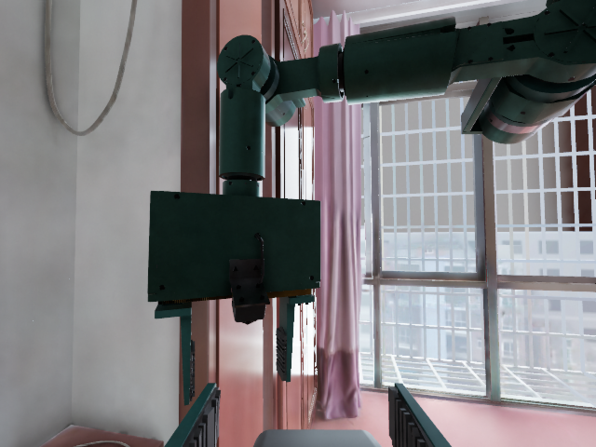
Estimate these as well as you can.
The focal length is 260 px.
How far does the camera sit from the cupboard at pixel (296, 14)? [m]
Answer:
1.261 m.
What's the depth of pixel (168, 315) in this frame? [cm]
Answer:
20.6 cm.
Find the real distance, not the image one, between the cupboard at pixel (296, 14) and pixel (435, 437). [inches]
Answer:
63.2 in.
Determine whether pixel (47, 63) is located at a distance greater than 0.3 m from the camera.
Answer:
Yes.
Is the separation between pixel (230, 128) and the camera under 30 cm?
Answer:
Yes.
